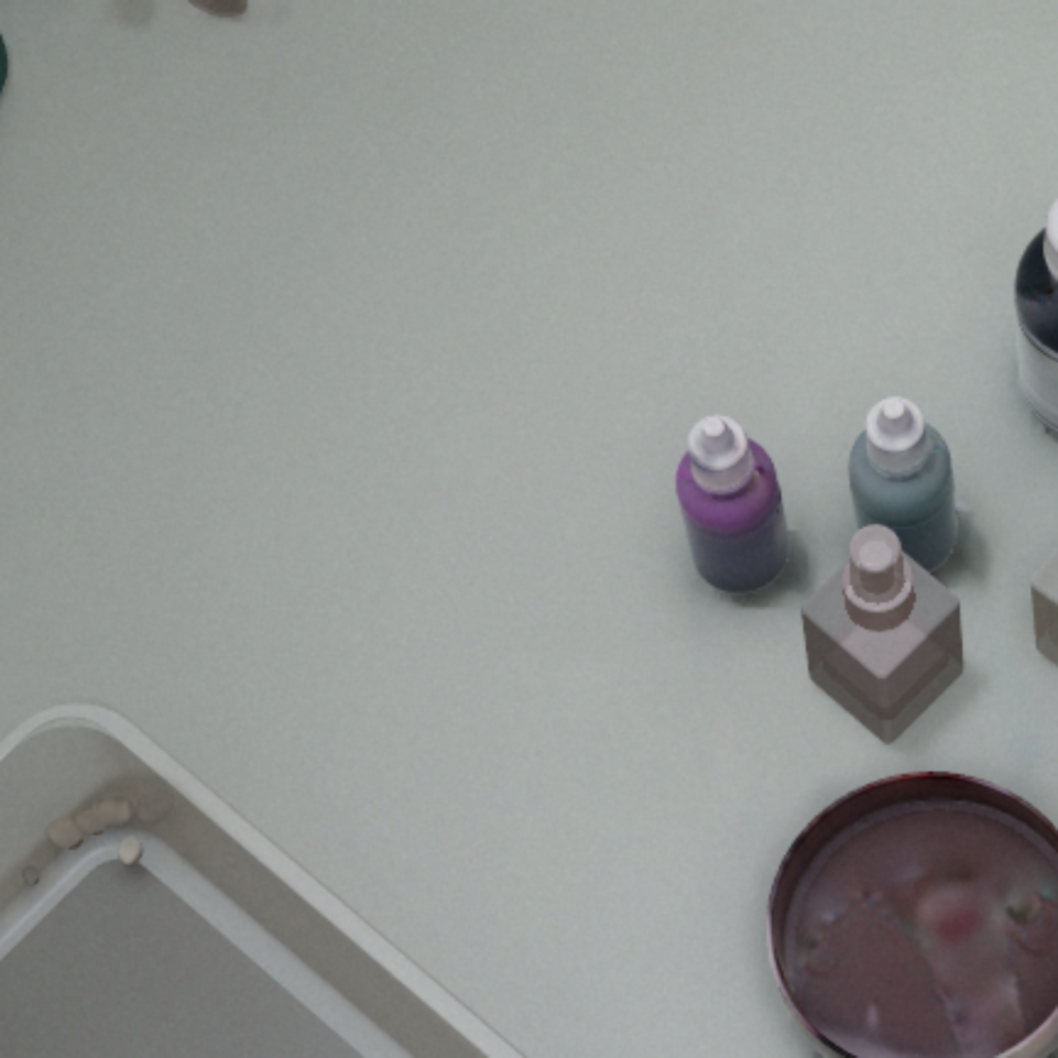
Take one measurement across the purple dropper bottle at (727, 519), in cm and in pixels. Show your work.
Real size ≈ 3.1 cm
Endpoints: (683, 528), (783, 508)
Apparent size = √((783 − 683)² + (528 − 508)²) = 102 px
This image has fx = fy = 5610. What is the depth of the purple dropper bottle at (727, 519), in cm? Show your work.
Distance from the camera = focal length × real size / apparent size = 5610 × 3.1 / 102 = 170.5 cm
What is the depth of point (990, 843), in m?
1.692
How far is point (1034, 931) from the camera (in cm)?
167.9
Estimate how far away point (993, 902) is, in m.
1.684
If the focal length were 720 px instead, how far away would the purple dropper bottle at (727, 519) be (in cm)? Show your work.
Distance from the camera = focal length × real size / apparent size = 720 × 3.1 / 102 = 21.9 cm
